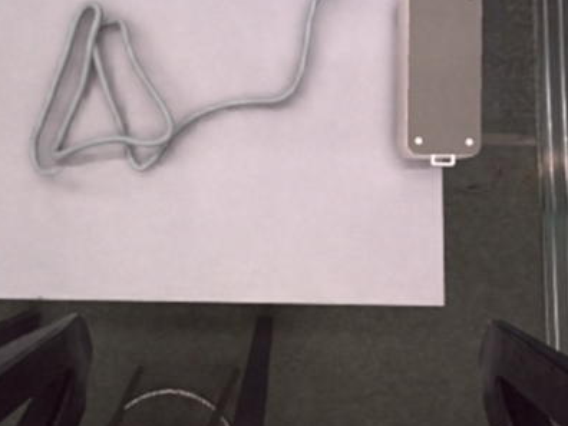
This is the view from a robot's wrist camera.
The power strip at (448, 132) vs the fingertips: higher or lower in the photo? higher
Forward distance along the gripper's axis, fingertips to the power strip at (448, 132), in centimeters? approximately 27.9 cm
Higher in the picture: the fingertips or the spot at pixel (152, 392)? the fingertips
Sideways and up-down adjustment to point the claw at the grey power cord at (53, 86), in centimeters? 22.4 cm left, 1.2 cm up
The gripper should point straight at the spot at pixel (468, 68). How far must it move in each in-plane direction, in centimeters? 17.1 cm right, 3.0 cm up
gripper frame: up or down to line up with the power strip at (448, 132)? down
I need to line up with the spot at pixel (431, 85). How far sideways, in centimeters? 13.6 cm right
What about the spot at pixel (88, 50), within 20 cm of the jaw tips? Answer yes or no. no
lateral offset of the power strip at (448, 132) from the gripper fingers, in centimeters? 15.2 cm right
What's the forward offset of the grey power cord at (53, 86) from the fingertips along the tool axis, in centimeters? approximately 30.6 cm
